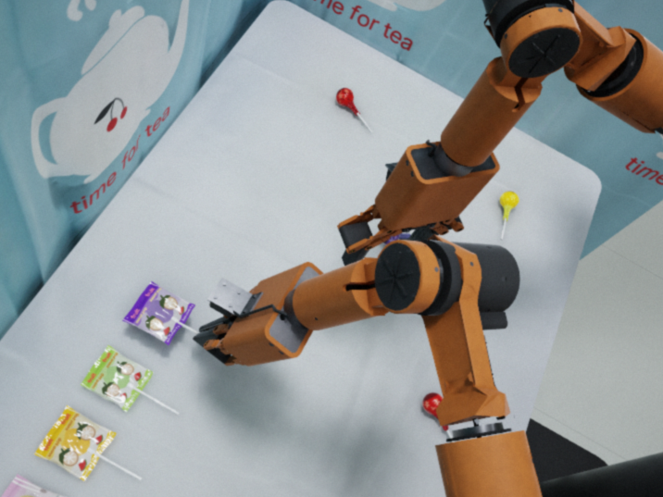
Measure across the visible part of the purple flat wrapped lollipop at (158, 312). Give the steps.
Physical size ≈ 7.9 cm
Opposite edges: (136, 300), (197, 333)
Size in the image = √((197 - 136)² + (333 - 300)²) = 69 px
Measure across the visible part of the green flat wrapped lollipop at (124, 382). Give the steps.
Physical size ≈ 10.9 cm
Opposite edges: (93, 364), (177, 414)
Size in the image = √((177 - 93)² + (414 - 364)²) = 98 px
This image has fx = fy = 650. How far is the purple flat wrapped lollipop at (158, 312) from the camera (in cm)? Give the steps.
Depth = focal length × physical size / size in the image = 650 × 7.9 / 69 = 74.4 cm
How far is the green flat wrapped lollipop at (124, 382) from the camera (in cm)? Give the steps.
Depth = focal length × physical size / size in the image = 650 × 10.9 / 98 = 72.3 cm
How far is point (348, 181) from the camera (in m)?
0.908
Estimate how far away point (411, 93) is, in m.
1.008
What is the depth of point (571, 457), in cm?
117.4
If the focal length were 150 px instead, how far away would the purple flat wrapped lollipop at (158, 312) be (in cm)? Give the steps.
Depth = focal length × physical size / size in the image = 150 × 7.9 / 69 = 17.2 cm
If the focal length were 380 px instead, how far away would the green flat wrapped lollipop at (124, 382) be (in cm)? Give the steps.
Depth = focal length × physical size / size in the image = 380 × 10.9 / 98 = 42.3 cm
